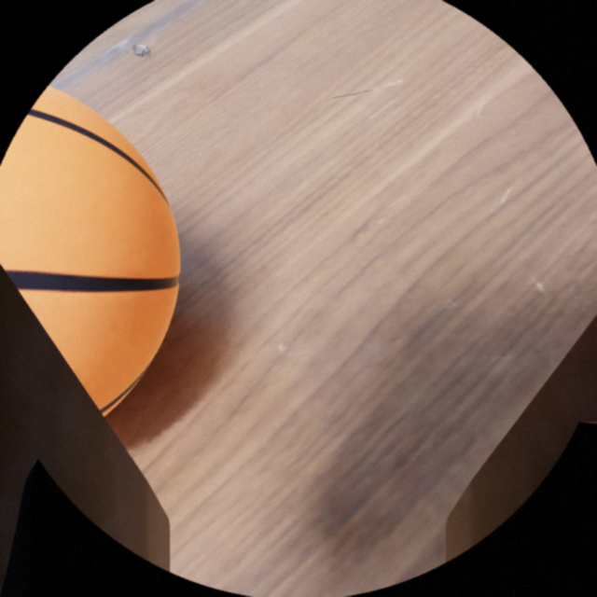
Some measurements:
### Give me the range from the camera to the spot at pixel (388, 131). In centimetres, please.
Looking through the camera, the spot at pixel (388, 131) is about 24.7 cm away.

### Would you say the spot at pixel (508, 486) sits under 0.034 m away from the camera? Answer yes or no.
no

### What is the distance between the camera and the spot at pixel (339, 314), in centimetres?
The distance from the camera to the spot at pixel (339, 314) is 19.0 cm.

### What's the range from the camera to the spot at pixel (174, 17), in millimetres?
The spot at pixel (174, 17) sits 382 mm from the camera.

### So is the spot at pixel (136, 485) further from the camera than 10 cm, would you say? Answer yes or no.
no

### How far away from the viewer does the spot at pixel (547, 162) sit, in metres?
The z-distance from the camera to the spot at pixel (547, 162) is 0.212 m.

